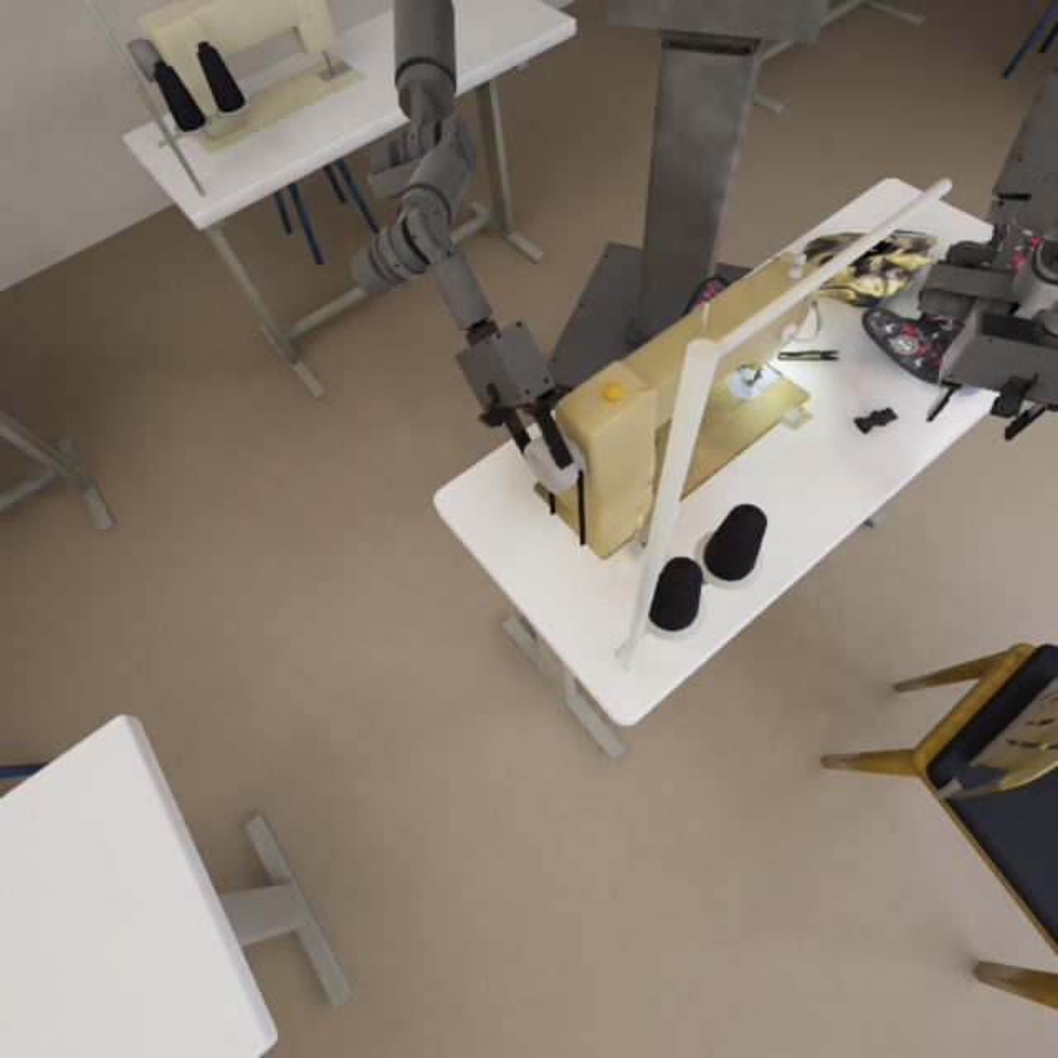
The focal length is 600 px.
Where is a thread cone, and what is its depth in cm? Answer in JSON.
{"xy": [734, 539], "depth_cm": 67.0}
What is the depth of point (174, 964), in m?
0.728
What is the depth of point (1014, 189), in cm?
82.9
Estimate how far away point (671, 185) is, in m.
1.154
